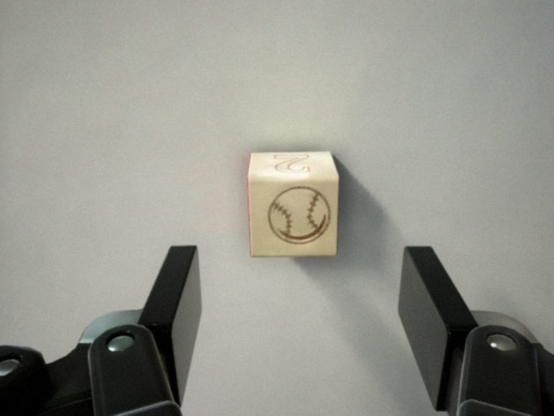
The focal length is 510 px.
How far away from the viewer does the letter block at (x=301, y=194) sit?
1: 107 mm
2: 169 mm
2

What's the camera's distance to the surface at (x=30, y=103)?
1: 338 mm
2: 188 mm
2

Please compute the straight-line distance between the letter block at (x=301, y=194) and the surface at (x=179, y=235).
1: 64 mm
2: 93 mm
1

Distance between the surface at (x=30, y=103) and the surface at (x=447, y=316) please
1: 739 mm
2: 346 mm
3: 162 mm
3

